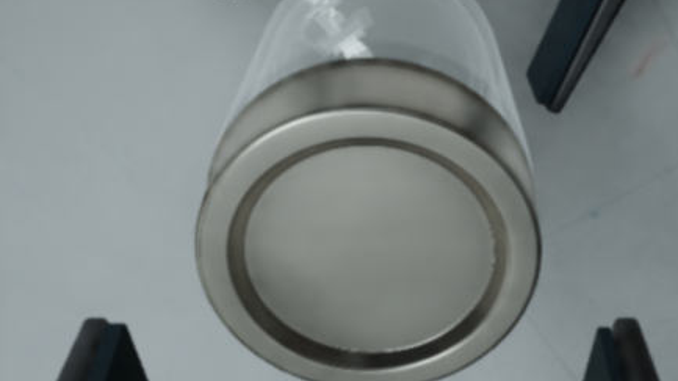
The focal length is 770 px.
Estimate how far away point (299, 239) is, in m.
0.157
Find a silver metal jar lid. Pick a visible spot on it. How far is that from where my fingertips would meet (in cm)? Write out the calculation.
Where the fingertips would meet: pixel (363, 360), depth ≈ 13.5 cm
Silver metal jar lid: pixel (415, 198), depth ≈ 15.1 cm
Forward = object depth - fingertip depth = 15.1 - 13.5 = 1.6 cm
Right of the fingertips ≈ 1.0 cm
Down from the fingertips ≈ -3.0 cm
Distance = √(forward² + right² + down²) = √(1.6² + 1.0² + (-3.0)²) = 3.5 cm
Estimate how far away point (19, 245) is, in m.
0.281
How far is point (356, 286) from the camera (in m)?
0.164
